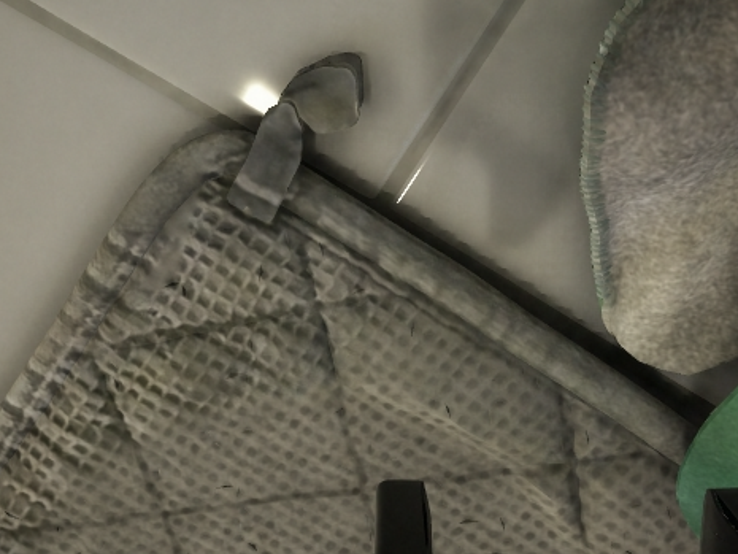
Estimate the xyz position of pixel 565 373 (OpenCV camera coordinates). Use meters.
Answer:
(0.042, 0.021, 0.230)

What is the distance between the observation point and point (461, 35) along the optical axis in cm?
21.1

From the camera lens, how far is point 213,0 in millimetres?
212

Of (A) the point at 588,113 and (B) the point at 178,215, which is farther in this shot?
(B) the point at 178,215

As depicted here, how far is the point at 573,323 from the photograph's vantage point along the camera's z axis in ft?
0.777

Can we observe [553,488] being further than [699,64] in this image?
Yes

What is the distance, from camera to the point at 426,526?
147 millimetres

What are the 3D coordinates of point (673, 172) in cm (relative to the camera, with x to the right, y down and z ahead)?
(5.5, -1.9, 19.1)

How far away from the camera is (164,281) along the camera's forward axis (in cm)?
22.8

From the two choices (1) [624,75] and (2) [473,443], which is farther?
(2) [473,443]

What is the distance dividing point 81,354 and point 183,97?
0.062 m

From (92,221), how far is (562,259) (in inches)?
4.03

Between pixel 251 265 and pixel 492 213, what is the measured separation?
5.2cm

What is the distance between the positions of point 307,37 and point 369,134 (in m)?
0.023

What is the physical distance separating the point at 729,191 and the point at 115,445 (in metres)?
0.147

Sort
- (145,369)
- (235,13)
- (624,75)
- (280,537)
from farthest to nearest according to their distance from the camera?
(280,537) → (145,369) → (235,13) → (624,75)

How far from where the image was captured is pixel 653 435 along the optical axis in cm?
23.6

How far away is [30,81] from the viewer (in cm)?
22.3

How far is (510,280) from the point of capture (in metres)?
0.233

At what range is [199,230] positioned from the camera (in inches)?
8.75

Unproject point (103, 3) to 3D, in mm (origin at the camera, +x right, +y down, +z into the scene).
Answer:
(-53, -54, 215)

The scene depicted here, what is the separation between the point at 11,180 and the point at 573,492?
142 mm

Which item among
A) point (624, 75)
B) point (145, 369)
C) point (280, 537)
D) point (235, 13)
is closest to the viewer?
point (624, 75)
